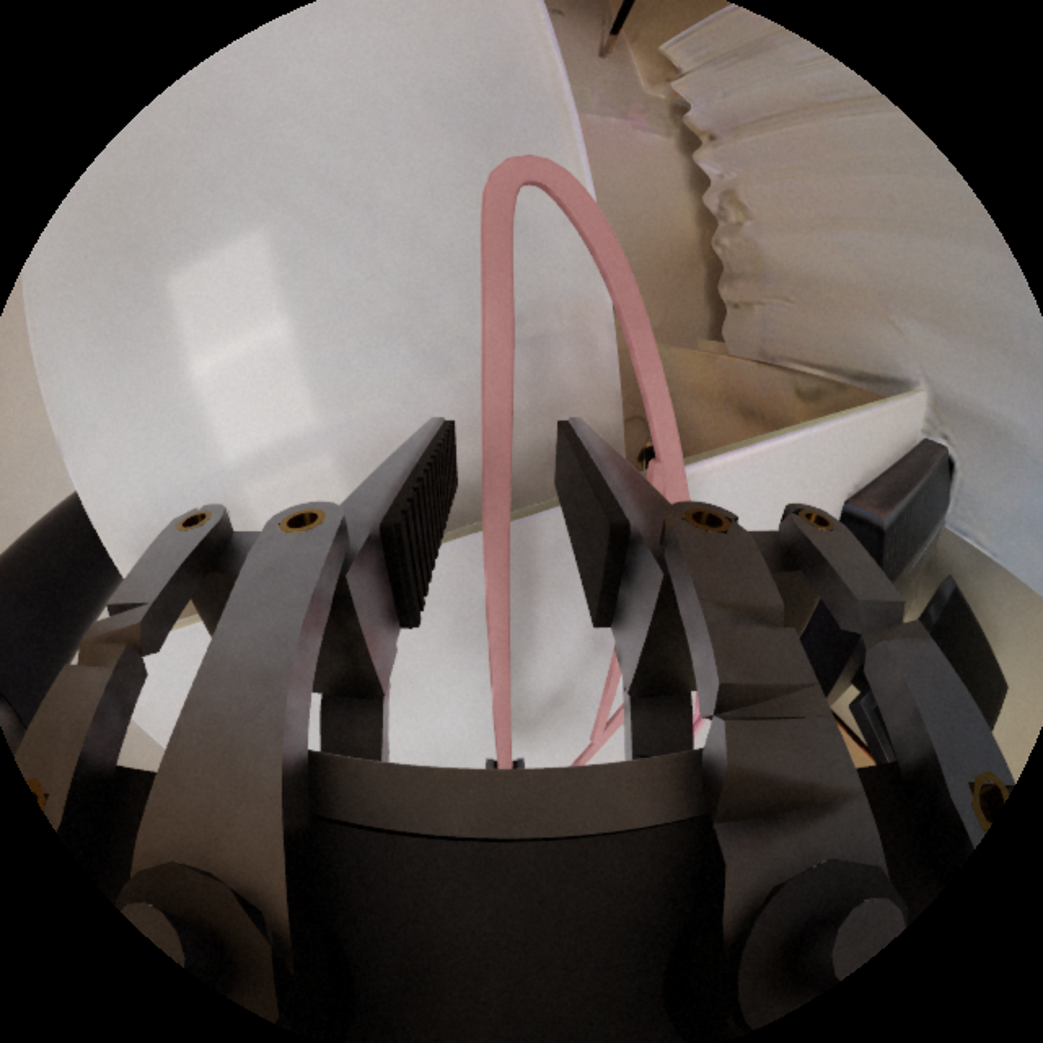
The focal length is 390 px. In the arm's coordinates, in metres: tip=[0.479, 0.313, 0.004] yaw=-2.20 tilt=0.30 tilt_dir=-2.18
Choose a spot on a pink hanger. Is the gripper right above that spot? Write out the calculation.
Pink hanger: pixel (548, 170)
Going straight down, the gripper lands at: (498, 445)
Offset right in the image ≈ 0.015 m
Offset up in the image ≈ 0.089 m
Image right, in the arm's axes = (cos(yaw), sin(yaw)) = (cos(-2.20), sin(-2.20)) = (-0.589, -0.808)
Image up, in the arm's axes = (-sin(yaw), cos(yaw)) = (0.808, -0.589)
Move = offset right × image right + offset up × image up = 0.015 × (-0.589, -0.808) + 0.089 × (0.808, -0.589) = (0.063, -0.065) m
New position = tip + move = (0.479, 0.313) + (0.063, -0.065) = (0.542, 0.248) m
Length of the move = √(0.063² + (-0.065)²) = 0.091 m
Lined up (within 0.02 m)? 0.091 ≥ 0.02, so no
